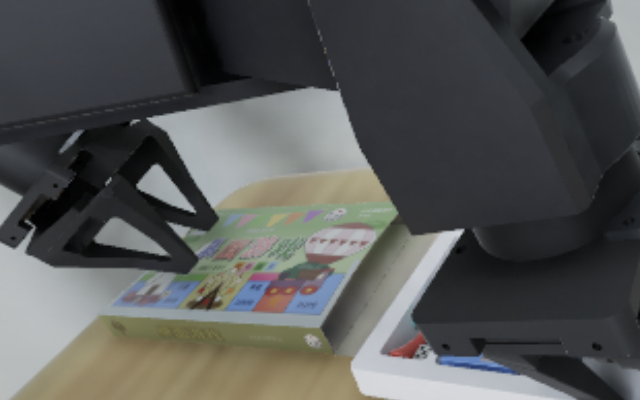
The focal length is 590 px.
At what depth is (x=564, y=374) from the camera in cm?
18.9

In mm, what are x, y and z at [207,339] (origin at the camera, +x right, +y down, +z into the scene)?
(-60, 84, 411)

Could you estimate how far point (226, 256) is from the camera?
454 millimetres

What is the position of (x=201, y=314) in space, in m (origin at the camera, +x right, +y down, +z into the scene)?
(-0.063, 0.068, 0.406)

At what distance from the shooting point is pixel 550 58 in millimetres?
135

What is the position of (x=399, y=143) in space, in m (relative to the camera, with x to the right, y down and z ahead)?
(0.021, -0.014, 0.146)

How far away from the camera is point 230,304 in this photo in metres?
0.40

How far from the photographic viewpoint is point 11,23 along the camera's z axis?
0.16m

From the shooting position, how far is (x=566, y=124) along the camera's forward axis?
12.2 centimetres

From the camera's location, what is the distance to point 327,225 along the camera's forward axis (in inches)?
16.88

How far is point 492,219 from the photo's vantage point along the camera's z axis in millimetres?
143

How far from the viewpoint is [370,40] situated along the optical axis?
0.13m
